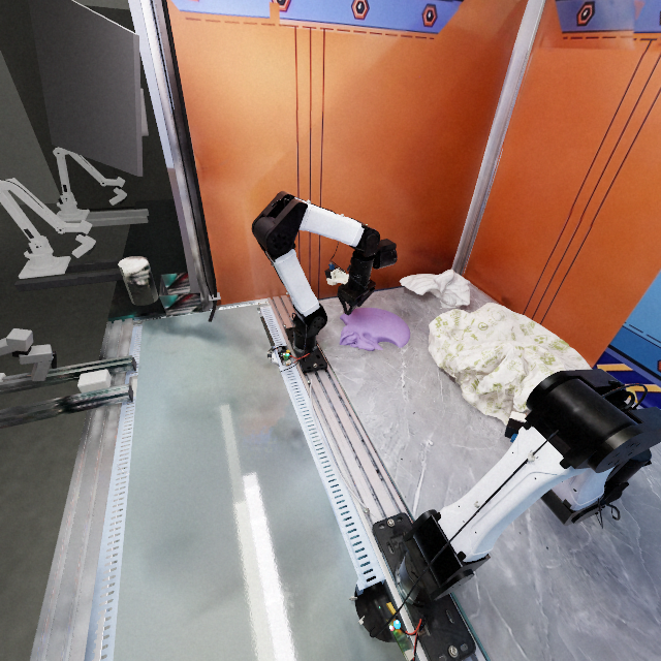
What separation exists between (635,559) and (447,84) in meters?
1.214

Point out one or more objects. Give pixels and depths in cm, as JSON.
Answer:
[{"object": "white cloth", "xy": [439, 286], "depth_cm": 119.1}]

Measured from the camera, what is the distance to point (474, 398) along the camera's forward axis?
0.828 meters

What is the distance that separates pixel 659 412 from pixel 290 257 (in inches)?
25.56

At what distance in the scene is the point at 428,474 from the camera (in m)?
0.699

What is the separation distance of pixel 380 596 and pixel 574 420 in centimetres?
44.5

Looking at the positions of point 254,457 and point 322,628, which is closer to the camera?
point 322,628

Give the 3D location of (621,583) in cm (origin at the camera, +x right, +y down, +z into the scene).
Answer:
(47.9, 41.6, 56.0)

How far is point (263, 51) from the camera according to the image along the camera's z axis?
819 mm

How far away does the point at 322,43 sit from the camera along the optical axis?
2.790ft

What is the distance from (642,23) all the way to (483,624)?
4.132 ft

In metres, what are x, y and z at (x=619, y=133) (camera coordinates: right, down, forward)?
(0.720, -0.491, 0.848)

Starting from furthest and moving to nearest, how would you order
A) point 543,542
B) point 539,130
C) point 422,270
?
point 422,270, point 539,130, point 543,542

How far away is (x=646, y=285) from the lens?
0.855 metres

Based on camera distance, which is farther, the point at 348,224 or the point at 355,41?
the point at 355,41

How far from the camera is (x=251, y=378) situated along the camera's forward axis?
897mm

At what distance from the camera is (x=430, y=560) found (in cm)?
46.4

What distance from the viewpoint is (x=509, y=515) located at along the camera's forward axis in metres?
0.406
